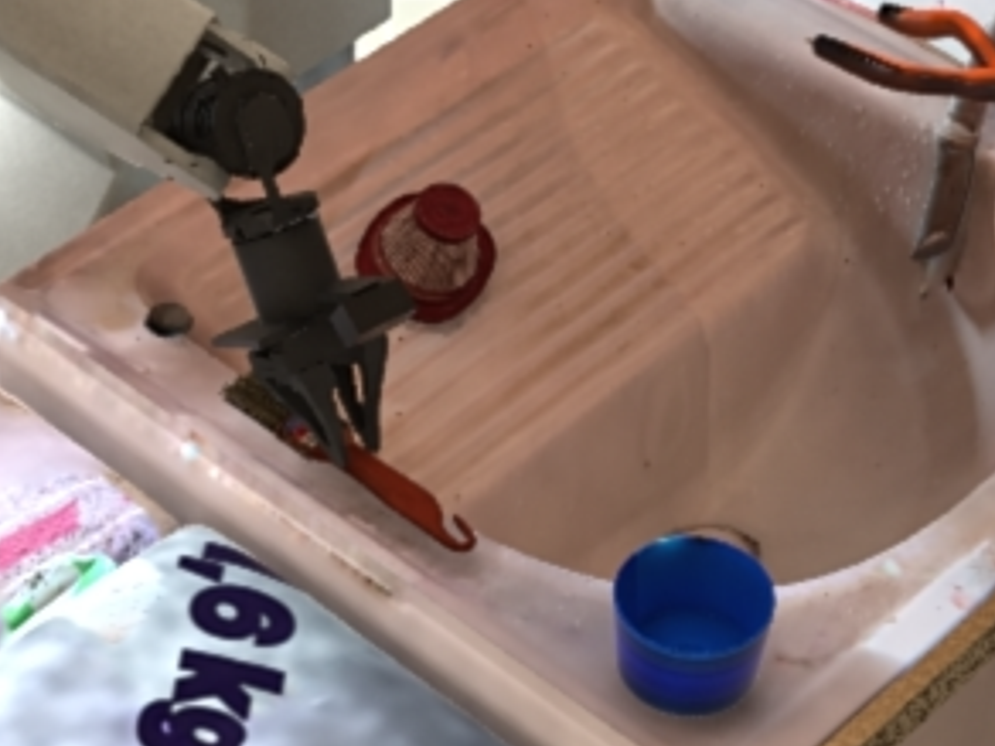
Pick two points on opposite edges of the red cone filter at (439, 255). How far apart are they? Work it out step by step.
True size ≈ 9.2 cm
Edge pixels: (385, 208), (482, 292)
Size in pixels = √((482 - 385)² + (292 - 208)²) = 128 px
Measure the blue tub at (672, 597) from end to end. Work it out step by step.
True size ≈ 11.0 cm
Edge pixels: (695, 535), (695, 718)
Size in pixels = 718 - 535 = 183 px
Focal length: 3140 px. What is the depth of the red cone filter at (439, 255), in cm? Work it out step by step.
Distance from the camera = focal length × true size / size in pixels = 3140 × 9.2 / 128 = 225.7 cm
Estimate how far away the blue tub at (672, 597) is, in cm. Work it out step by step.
Distance from the camera = focal length × true size / size in pixels = 3140 × 11.0 / 183 = 188.7 cm
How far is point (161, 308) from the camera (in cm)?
207.8
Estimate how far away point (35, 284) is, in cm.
209.5
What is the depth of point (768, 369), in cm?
233.1
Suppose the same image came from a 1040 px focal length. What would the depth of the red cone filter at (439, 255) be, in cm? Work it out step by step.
Distance from the camera = focal length × true size / size in pixels = 1040 × 9.2 / 128 = 74.8 cm
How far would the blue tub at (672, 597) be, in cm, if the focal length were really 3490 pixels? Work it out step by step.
Distance from the camera = focal length × true size / size in pixels = 3490 × 11.0 / 183 = 209.8 cm
